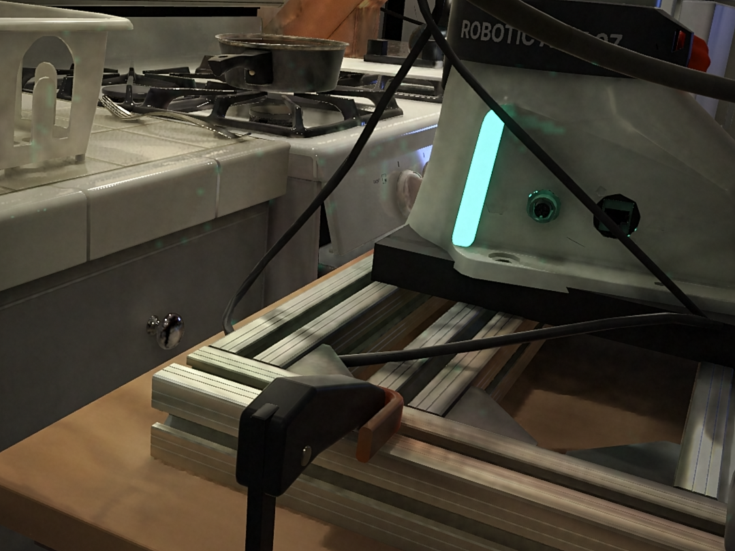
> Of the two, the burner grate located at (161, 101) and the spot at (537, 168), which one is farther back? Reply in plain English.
I think the burner grate located at (161, 101).
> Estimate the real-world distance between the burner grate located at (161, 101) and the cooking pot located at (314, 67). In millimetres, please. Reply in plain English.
Looks like 182mm.
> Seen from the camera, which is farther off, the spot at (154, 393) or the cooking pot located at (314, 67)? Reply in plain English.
The farther one is the cooking pot located at (314, 67).
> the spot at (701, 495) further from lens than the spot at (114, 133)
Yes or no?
no
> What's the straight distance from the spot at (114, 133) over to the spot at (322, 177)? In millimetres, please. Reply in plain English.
202mm or so.
